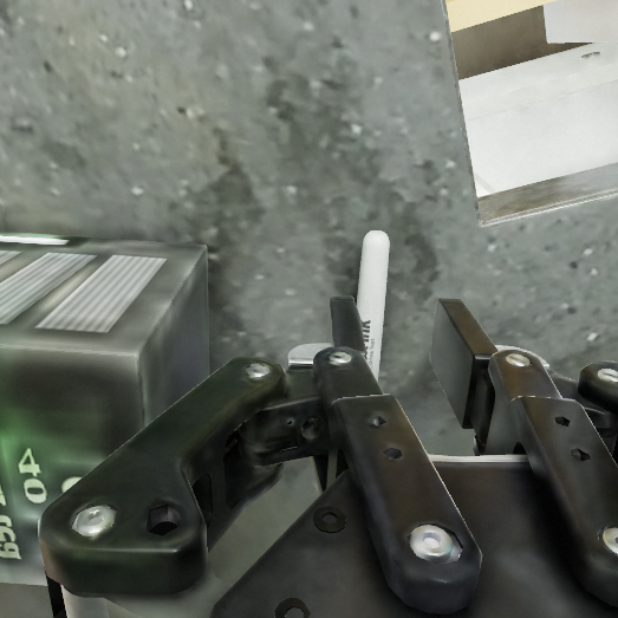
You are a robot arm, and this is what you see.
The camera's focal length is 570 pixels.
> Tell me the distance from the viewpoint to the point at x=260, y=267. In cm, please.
~22.4 centimetres.
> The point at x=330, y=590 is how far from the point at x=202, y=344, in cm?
~15.7 centimetres.
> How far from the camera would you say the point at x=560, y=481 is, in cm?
~8.5 centimetres.
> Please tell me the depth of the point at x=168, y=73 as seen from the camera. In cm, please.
~19.5 centimetres.
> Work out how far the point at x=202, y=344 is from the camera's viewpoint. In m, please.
~0.223 metres.
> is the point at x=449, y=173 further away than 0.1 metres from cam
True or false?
True.
